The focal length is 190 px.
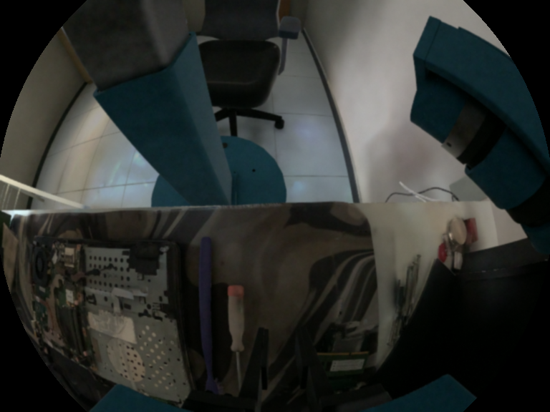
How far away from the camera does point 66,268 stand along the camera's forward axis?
137 millimetres

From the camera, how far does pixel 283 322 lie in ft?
0.546

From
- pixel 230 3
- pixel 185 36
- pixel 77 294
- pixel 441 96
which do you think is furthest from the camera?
pixel 230 3

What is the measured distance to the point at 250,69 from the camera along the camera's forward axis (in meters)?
0.714

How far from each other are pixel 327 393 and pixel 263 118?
1.202m

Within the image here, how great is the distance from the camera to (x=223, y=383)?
13.8cm

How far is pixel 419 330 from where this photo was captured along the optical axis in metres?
0.160

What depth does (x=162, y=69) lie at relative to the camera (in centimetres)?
16.4

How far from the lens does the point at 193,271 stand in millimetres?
176

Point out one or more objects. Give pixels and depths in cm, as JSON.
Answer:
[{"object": "open laptop", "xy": [88, 299], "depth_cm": 13.6}, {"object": "green memory module", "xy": [333, 360], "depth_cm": 14.6}, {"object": "purple brush", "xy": [205, 252], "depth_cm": 17.8}]

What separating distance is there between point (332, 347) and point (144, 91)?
14.61 inches

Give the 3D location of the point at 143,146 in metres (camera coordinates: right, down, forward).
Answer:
(-0.241, -0.109, 0.283)

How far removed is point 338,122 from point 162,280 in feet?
4.286

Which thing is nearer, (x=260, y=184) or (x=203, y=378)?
(x=203, y=378)

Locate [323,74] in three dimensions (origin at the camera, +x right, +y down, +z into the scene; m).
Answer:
(0.407, -1.112, 1.319)

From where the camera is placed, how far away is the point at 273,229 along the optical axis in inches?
7.70

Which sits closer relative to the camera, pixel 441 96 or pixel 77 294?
pixel 441 96

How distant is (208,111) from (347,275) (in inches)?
14.98
